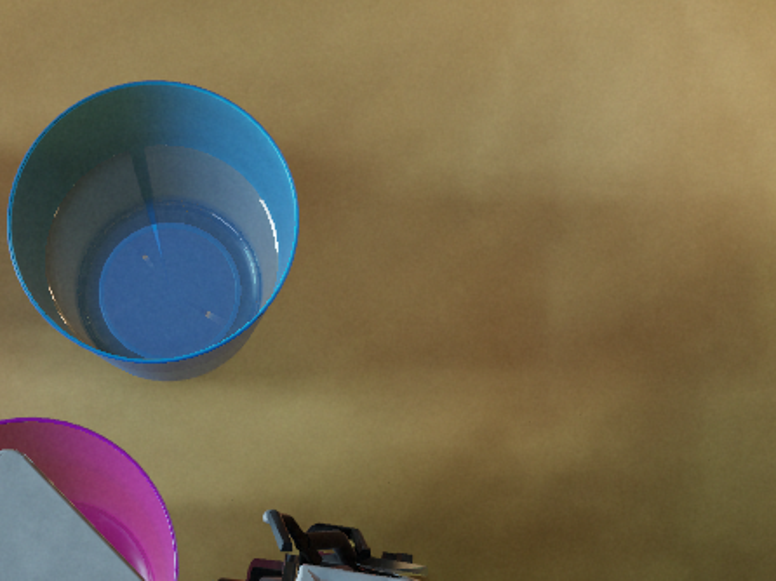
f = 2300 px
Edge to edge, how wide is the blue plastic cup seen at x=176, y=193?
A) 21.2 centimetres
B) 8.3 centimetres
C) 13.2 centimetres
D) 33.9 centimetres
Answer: B)
